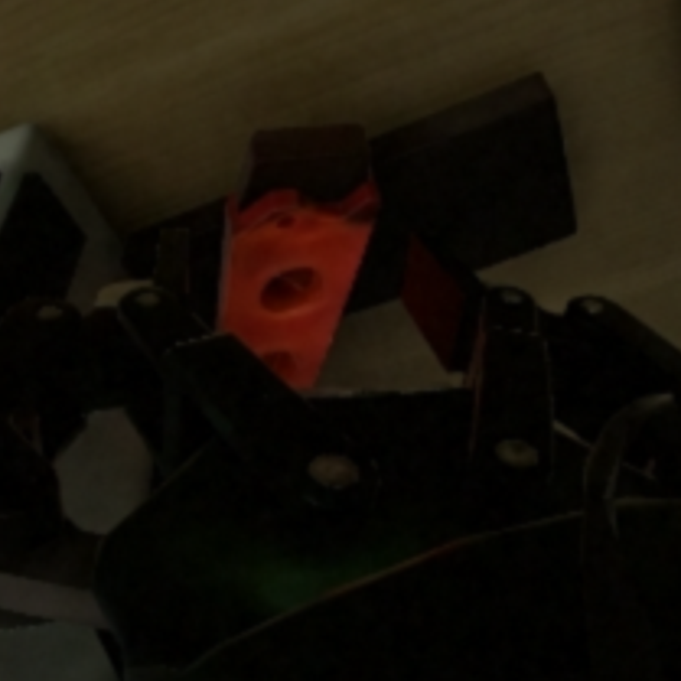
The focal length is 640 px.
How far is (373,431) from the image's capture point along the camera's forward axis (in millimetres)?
97

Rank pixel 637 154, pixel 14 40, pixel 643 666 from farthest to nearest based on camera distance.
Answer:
pixel 637 154, pixel 14 40, pixel 643 666

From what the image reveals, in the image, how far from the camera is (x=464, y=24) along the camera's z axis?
16.6 centimetres

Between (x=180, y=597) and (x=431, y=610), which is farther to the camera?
(x=180, y=597)

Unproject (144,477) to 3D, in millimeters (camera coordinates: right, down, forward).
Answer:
(-65, 50, 214)

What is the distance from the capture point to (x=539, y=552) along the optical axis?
0.150ft

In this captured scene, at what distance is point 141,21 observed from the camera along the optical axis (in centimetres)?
15.5

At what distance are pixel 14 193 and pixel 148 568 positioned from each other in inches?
5.24

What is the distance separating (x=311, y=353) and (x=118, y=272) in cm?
7.7

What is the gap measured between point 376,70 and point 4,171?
115mm

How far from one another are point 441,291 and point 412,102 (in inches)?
2.71

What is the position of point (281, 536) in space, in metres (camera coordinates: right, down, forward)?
(-0.006, 0.024, 0.077)

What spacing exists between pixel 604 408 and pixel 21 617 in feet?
0.40

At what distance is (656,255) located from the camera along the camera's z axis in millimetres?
260

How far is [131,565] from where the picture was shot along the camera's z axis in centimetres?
6.9

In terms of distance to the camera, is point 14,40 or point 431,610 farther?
point 14,40

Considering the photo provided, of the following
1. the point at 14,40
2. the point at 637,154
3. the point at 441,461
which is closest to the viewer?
the point at 441,461

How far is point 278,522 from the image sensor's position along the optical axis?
0.08 metres

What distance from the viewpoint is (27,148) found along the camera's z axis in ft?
0.55

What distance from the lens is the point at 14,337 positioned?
0.10 meters

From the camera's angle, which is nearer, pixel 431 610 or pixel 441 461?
pixel 431 610

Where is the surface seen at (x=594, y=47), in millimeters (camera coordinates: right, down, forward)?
(84, -84, 176)
